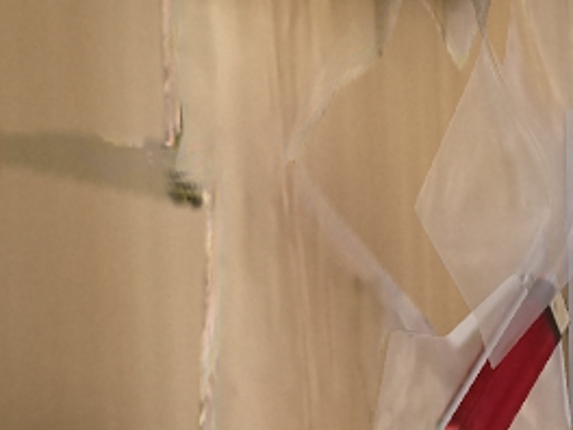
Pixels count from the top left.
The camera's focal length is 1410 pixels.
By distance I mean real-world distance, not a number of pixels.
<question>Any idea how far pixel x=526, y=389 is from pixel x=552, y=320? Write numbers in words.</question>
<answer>Thirty millimetres.</answer>
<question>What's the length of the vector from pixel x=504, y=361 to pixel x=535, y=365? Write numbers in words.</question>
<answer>Twenty millimetres.</answer>
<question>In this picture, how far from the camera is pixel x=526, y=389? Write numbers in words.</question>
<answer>Four hundred fifty-four millimetres.</answer>
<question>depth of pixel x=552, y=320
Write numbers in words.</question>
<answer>Four hundred seventy-two millimetres.</answer>
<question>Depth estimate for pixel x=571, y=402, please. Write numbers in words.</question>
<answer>Five hundred two millimetres.</answer>
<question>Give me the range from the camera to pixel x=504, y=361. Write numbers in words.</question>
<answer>Four hundred forty-four millimetres.</answer>
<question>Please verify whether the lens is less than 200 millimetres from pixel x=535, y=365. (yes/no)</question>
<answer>No.</answer>
